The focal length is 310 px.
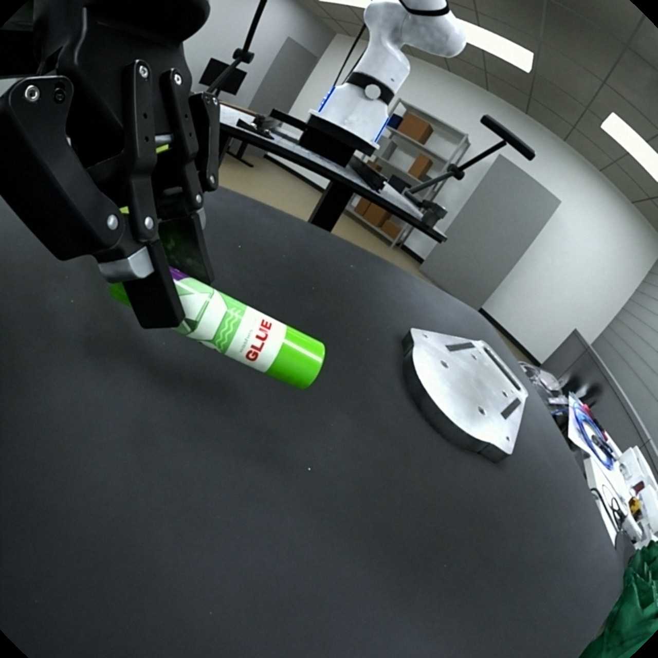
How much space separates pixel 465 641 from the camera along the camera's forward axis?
0.357 feet

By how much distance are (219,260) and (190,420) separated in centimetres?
18.9

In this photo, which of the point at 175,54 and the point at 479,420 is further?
the point at 479,420

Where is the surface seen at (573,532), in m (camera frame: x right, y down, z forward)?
(0.307, 0.255, 0.236)

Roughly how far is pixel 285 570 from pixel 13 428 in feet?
0.52

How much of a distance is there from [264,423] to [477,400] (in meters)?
0.24

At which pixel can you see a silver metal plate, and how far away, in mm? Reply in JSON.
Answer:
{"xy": [475, 408], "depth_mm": 294}

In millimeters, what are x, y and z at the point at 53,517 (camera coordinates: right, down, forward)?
(-122, 83, 78)

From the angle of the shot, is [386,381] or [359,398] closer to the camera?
[359,398]

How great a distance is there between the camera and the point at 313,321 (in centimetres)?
30.2

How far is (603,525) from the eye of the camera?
10.87 inches

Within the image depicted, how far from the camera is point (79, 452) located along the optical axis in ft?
0.35

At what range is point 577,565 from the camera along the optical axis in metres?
0.19

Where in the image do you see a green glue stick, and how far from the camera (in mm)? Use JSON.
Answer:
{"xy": [223, 321], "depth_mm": 130}

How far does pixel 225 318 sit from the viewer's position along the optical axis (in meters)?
0.13

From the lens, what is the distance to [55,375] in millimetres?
125

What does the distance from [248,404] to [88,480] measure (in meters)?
0.11

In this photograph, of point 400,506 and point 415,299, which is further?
point 415,299

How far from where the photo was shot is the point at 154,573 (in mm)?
88
